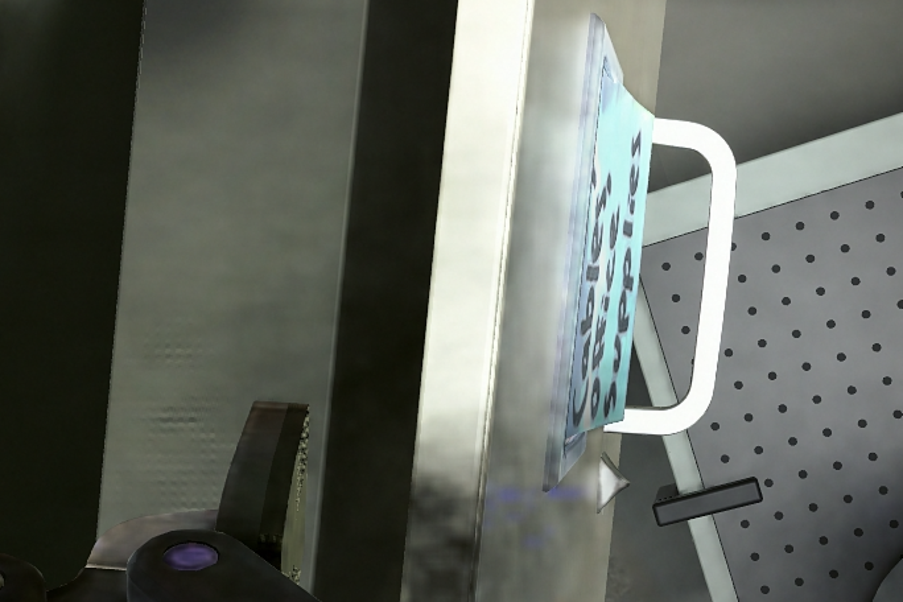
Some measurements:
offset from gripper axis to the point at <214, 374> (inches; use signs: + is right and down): [-3.1, 1.6]
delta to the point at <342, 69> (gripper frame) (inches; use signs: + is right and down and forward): [-1.7, -1.4, 5.9]
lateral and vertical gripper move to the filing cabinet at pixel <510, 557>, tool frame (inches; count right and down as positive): [-0.5, 1.0]
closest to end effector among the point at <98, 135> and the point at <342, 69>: point at <342, 69>
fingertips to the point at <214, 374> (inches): 6.3
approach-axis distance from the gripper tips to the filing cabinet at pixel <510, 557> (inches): 0.5
